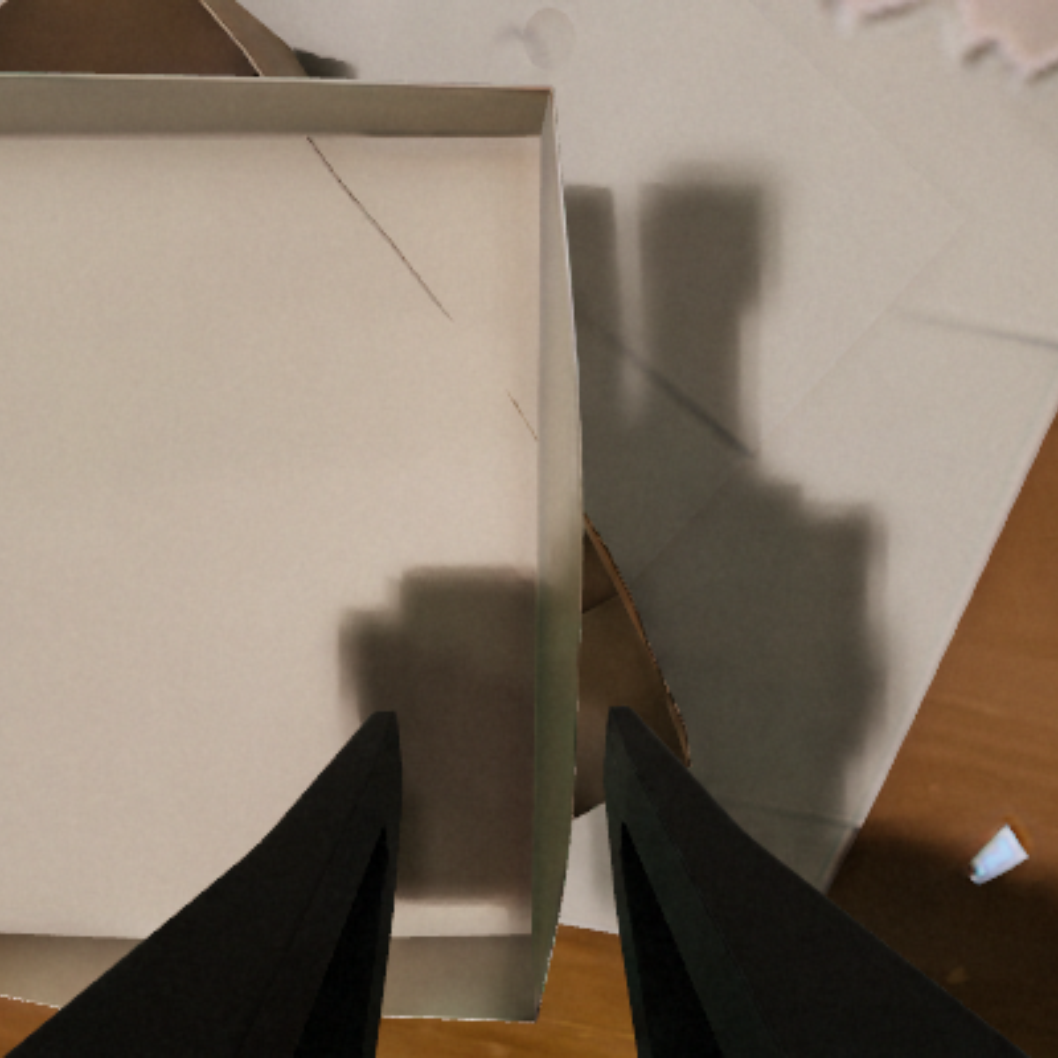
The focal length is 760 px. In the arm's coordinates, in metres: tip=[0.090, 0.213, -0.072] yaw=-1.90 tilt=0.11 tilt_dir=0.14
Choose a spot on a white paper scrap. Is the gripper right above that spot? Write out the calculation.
White paper scrap: pixel (979, 871)
Going straight down, the gripper lands at: (509, 639)
Offset right in the image ≈ 0.148 m
Offset up in the image ≈ -0.129 m
Image right, in the arm's axes = (cos(yaw), sin(yaw)) = (cos(-1.90), sin(-1.90)) = (-0.323, -0.946)
Image up, in the arm's axes = (-sin(yaw), cos(yaw)) = (0.946, -0.323)
Move = offset right × image right + offset up × image up = 0.148 × (-0.323, -0.946) + (-0.129) × (0.946, -0.323) = (-0.170, -0.098) m
Goal = tip + move = (0.090, 0.213) + (-0.170, -0.098) = (-0.080, 0.115) m
Length of the move = √((-0.170)² + (-0.098)²) = 0.196 m
Lined up (within 0.02 m)? 0.196 ≥ 0.02, so no
